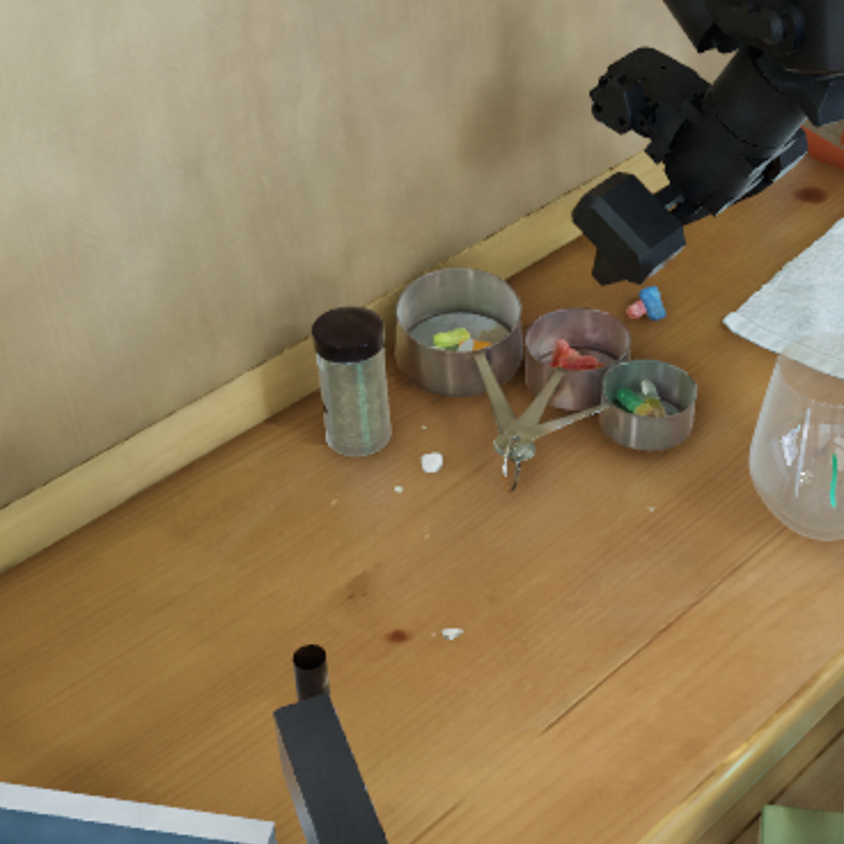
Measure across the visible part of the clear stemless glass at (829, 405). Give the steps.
Actual size ≈ 12.0 cm
Opposite edges: (829, 332), (829, 541)
Size in the image = 541 - 332 = 209 px
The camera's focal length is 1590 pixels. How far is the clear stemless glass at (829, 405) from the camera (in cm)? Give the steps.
Depth = focal length × actual size / size in the image = 1590 × 12.0 / 209 = 91.3 cm
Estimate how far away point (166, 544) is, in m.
0.939
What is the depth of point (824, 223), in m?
1.217
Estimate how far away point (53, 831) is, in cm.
71.5
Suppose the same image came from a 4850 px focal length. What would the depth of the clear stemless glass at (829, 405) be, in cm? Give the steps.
Depth = focal length × actual size / size in the image = 4850 × 12.0 / 209 = 278.5 cm
